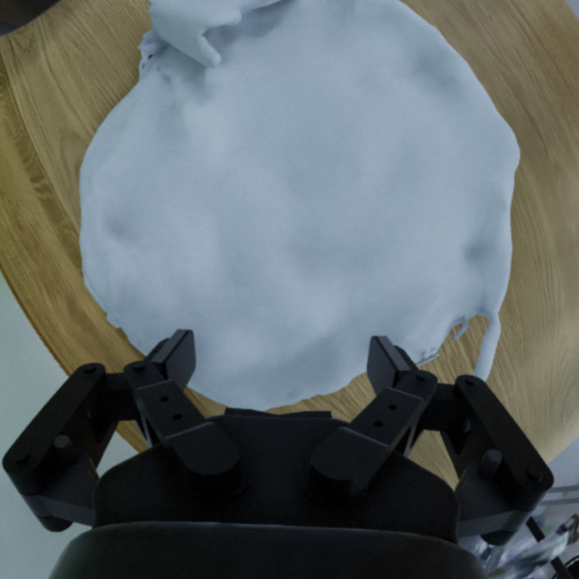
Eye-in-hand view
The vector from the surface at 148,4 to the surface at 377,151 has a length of two hundred thirty-two millimetres.
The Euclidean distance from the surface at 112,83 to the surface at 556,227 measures four hundred six millimetres.
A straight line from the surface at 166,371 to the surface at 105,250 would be eighty-seven millimetres long.
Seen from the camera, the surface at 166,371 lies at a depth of one hundred eight millimetres.
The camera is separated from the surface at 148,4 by one hundred sixty millimetres.
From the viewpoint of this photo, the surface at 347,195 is one hundred seventy-two millimetres away.
